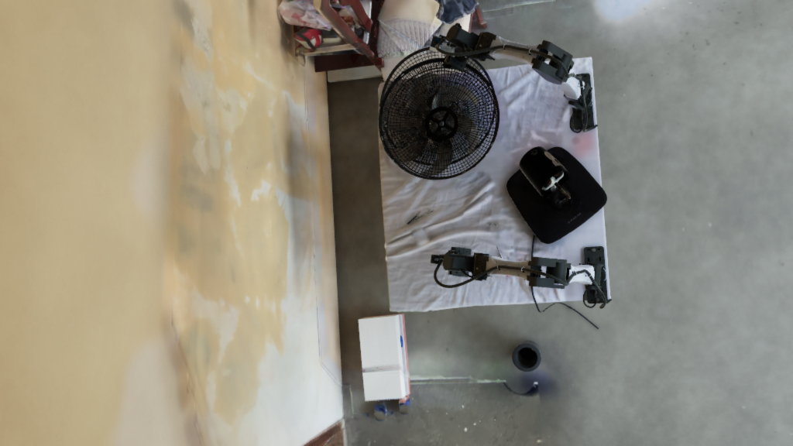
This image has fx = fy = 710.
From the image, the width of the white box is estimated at 0.6 ft.
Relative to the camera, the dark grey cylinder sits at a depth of 10.9 ft.
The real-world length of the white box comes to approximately 1.3 ft.
